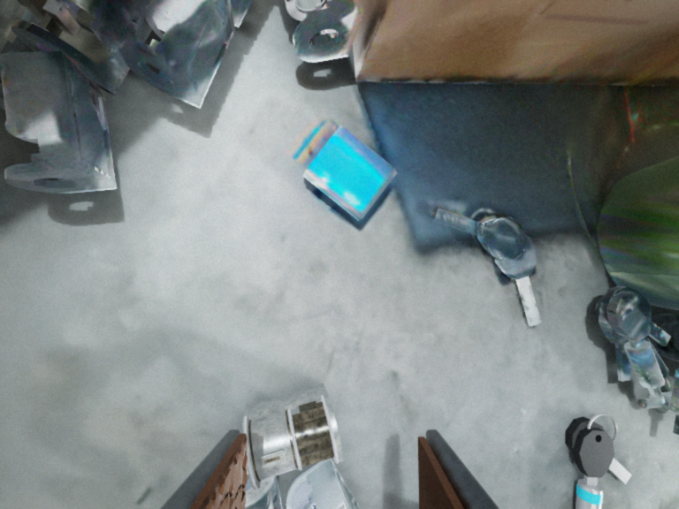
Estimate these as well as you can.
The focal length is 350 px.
From the camera, how far is the surface at 657,319?
(A) 20.0 centimetres
(B) 10.1 centimetres

(A) 20.0 centimetres

In this image, is the keys at 516,253 over 30 centimetres away from the camera?
(A) No
(B) Yes

(A) No

closest to cam between the surface at 484,502 and the surface at 476,16?
(A) the surface at 484,502
(B) the surface at 476,16

(A) the surface at 484,502

Which is closer to the camera if you compare the surface at 54,155 and the surface at 354,183?
(A) the surface at 354,183
(B) the surface at 54,155

(B) the surface at 54,155

the camera and the grey metal bracket at 46,86 more than 20 centimetres apart?
(A) Yes
(B) No

(B) No

